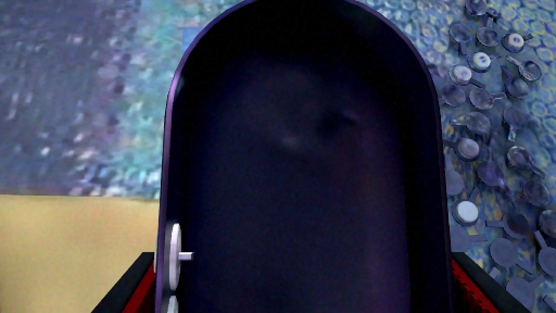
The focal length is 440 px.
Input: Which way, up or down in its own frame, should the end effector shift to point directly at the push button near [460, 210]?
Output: down
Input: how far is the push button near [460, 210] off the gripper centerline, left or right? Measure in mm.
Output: 92mm right
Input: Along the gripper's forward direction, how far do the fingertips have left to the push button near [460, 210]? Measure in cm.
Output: 9.8cm
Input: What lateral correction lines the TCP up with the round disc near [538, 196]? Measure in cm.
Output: 14.0cm right
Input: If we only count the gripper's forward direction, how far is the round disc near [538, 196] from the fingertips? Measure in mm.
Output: 109mm
